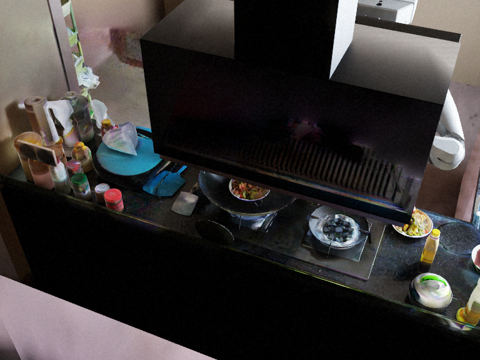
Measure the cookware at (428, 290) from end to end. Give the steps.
True size ~ 14.1 cm
Edge pixels: (410, 290), (451, 290)
Size in the image = 451 - 410 = 41 px
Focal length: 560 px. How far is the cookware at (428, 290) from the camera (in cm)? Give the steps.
Depth = focal length * true size / size in the image = 560 * 14.1 / 41 = 192.6 cm
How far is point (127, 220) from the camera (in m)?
2.41
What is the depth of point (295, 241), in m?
2.31
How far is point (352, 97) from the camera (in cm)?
195.4
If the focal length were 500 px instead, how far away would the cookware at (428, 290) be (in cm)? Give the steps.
Depth = focal length * true size / size in the image = 500 * 14.1 / 41 = 172.0 cm
